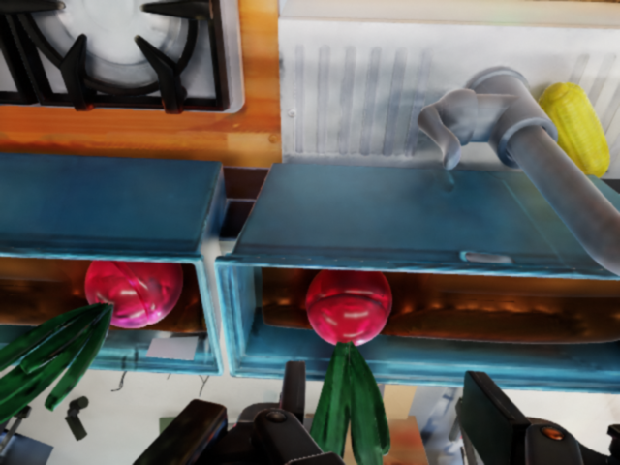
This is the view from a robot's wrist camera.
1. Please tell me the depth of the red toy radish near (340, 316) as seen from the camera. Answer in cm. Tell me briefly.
Depth: 23.4 centimeters.
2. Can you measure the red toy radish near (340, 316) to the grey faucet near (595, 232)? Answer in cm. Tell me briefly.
Just about 12.6 centimeters.
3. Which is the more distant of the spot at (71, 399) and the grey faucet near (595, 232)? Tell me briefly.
It would be the spot at (71, 399).
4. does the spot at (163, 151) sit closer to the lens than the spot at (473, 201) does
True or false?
False.
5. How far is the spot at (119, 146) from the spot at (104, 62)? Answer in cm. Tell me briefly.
The distance is about 7.7 centimeters.
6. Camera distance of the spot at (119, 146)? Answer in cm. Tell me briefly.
The spot at (119, 146) sits about 35.6 centimeters away.
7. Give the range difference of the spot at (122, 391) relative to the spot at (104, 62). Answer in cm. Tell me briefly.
The spot at (122, 391) sits 136.1 centimeters further back.
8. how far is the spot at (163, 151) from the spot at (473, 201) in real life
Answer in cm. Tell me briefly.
Best guess: 24.9 centimeters.
